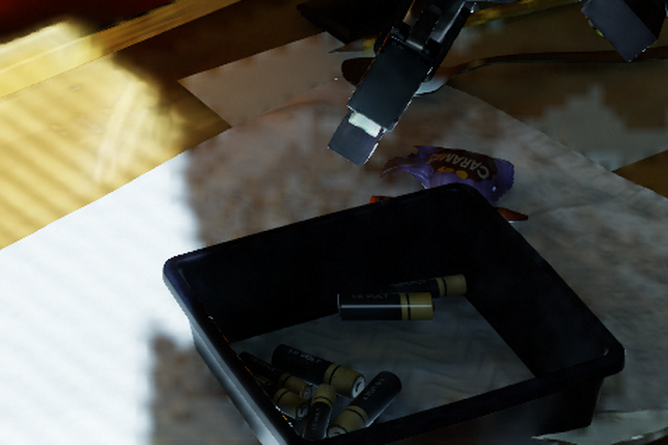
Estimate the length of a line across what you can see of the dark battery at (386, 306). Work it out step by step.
Physical size ~ 4.8 cm
Opposite edges: (338, 308), (434, 305)
Apparent size = sqrt((434 - 338)**2 + (308 - 305)**2) = 96 px
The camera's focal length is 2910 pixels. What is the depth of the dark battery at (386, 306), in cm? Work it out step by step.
Distance from the camera = focal length * physical size / apparent size = 2910 * 4.8 / 96 = 145.5 cm
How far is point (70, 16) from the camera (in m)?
1.695
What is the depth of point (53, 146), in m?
1.609
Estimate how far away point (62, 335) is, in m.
1.453
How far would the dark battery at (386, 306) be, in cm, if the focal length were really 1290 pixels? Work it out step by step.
Distance from the camera = focal length * physical size / apparent size = 1290 * 4.8 / 96 = 64.5 cm
